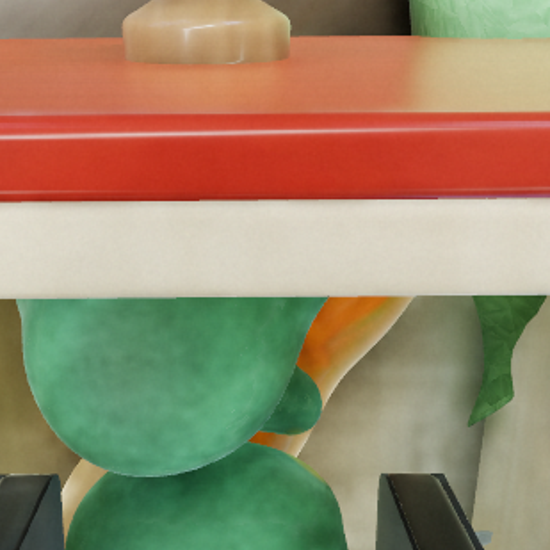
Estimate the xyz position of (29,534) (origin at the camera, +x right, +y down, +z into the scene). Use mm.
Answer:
(-25, 27, 74)

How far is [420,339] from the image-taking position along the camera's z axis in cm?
13.8

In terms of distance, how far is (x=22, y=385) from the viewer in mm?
137

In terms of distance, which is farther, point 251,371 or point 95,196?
point 251,371

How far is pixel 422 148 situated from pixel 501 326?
0.097 meters

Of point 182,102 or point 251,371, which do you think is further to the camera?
point 251,371

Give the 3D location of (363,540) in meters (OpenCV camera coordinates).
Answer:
(0.018, 0.055, 0.154)

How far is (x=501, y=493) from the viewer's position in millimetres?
137

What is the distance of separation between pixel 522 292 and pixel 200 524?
0.063 meters

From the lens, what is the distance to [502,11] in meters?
0.115

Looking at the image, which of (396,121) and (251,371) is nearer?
(396,121)

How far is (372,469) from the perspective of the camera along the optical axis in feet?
0.485

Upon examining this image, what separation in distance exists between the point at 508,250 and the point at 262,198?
0.049 ft

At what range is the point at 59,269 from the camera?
0.043 m

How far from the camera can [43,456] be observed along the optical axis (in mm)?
143

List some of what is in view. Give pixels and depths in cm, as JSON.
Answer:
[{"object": "green toy", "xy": [178, 508], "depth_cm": 9.6}]

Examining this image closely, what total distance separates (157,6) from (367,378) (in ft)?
0.283

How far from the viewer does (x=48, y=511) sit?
8.2 cm
